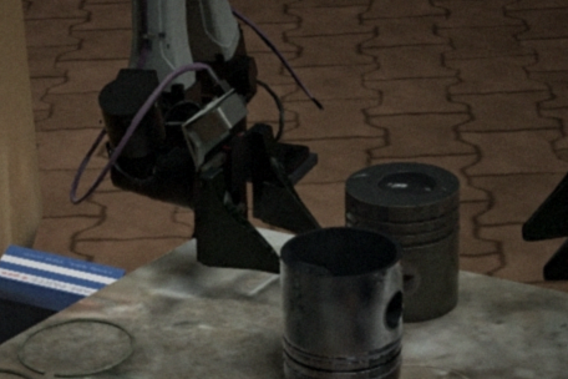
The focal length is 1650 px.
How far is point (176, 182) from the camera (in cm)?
162.7
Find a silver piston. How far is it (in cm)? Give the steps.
Pixel: (321, 355)
Edges: (281, 313), (402, 311)
Size in the image = sqrt((402 - 281)^2 + (313 - 311)^2) = 121 px
Physical size: about 10.5 cm
Depth = focal length * physical size / size in the image = 1650 * 10.5 / 121 = 143.2 cm
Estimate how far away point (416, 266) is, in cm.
153.0
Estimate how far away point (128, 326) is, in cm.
159.1
